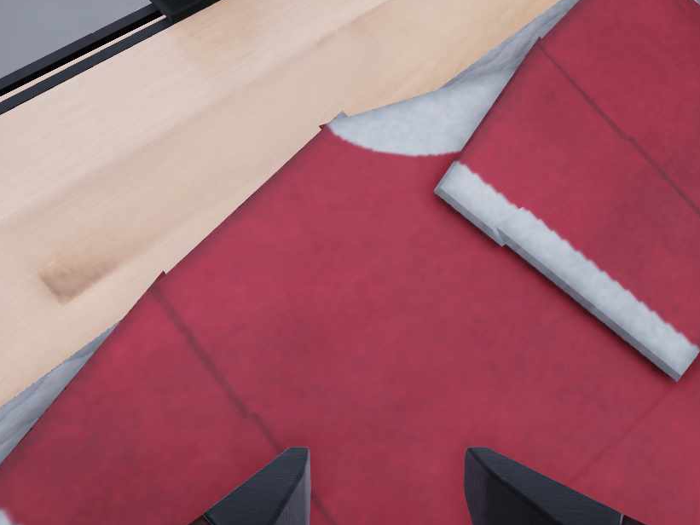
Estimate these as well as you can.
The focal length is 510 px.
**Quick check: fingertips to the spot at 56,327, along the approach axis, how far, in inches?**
approximately 4.4 in

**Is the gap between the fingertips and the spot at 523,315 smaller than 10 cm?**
yes

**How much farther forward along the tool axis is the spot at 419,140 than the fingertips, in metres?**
approximately 0.088 m

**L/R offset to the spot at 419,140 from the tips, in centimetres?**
right 1.8 cm

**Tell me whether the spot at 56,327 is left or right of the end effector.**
left

